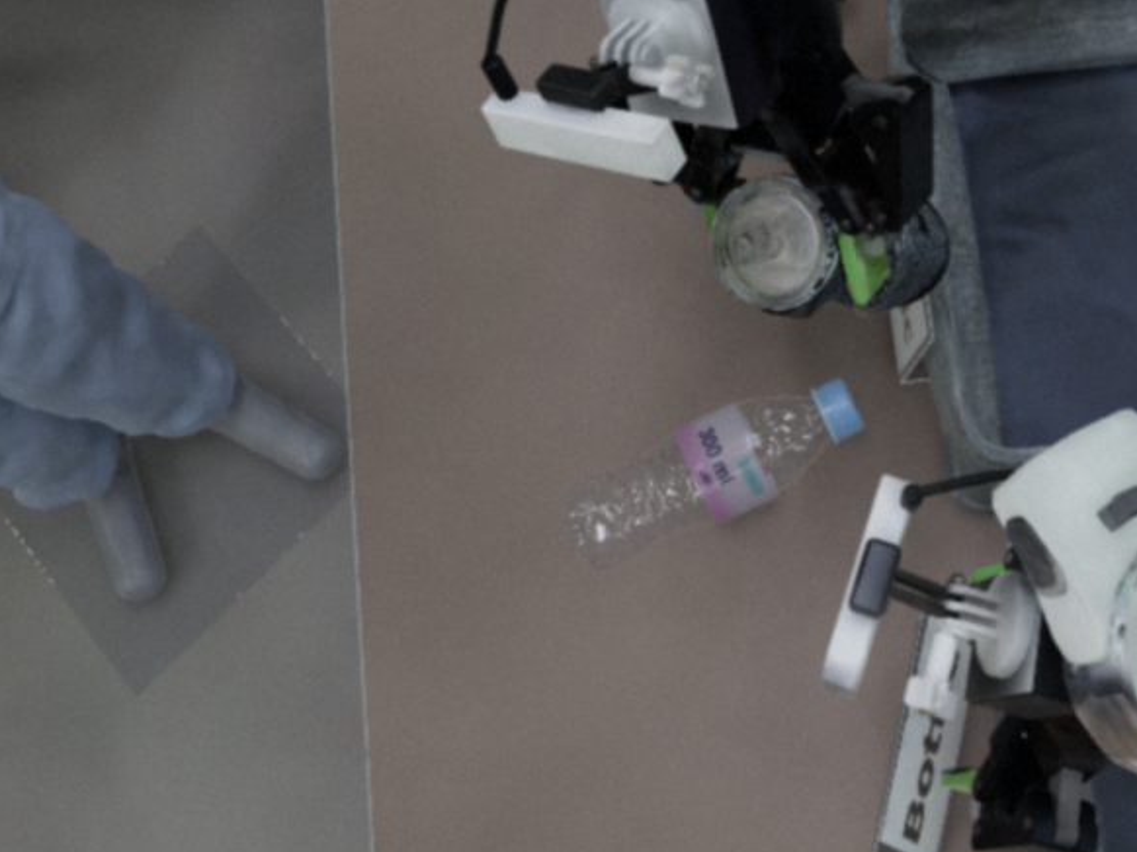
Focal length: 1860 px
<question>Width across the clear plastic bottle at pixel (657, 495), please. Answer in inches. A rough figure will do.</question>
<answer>2 in.</answer>
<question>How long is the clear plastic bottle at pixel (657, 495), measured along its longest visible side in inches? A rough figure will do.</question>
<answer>6 in.</answer>
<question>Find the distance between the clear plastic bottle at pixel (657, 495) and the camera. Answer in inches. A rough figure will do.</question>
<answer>39 in.</answer>
